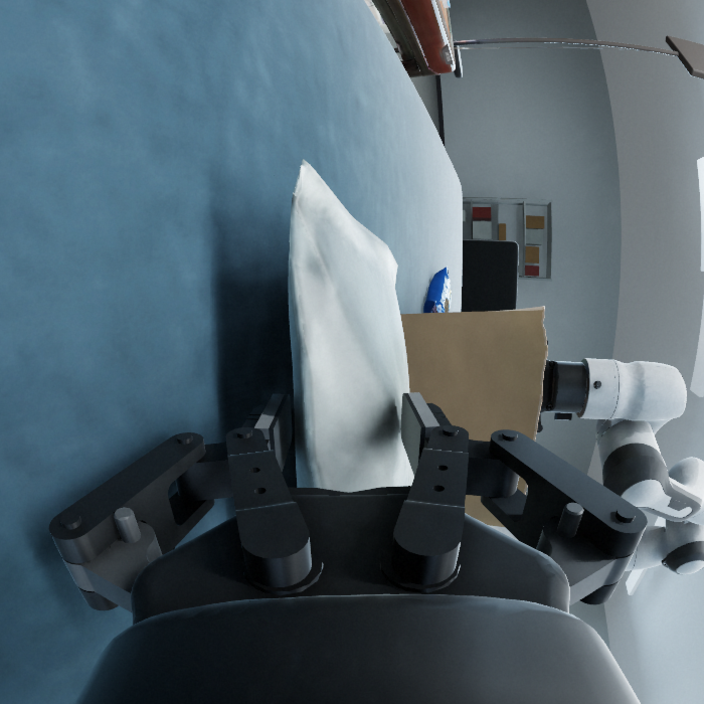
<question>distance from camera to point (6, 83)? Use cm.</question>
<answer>That's 4.3 centimeters.</answer>
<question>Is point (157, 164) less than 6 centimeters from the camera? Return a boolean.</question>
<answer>False</answer>
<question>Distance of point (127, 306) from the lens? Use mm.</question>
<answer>That's 95 millimeters.</answer>
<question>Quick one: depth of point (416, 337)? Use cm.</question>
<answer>38.7 centimeters.</answer>
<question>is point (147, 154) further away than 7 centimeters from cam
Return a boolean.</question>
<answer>True</answer>
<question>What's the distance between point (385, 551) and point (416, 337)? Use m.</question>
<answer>approx 0.333 meters</answer>
